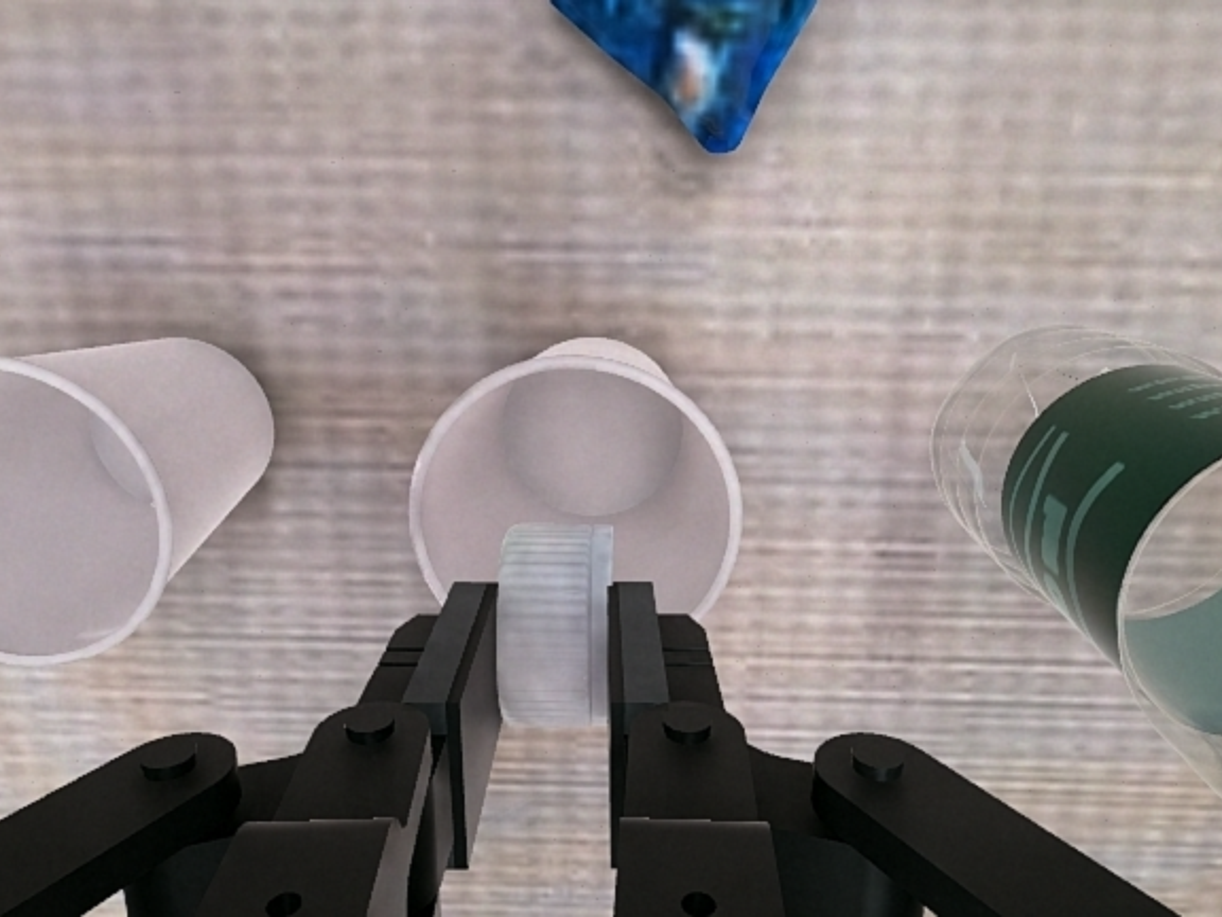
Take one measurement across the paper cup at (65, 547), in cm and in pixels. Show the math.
Physical size ~ 6.6 cm
Endpoints: (49, 352), (75, 661)
Size in pixels = sqrt((75 - 49)**2 + (661 - 352)**2) = 310 px
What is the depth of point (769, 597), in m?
0.282
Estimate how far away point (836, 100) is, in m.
0.242
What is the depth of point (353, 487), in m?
0.276
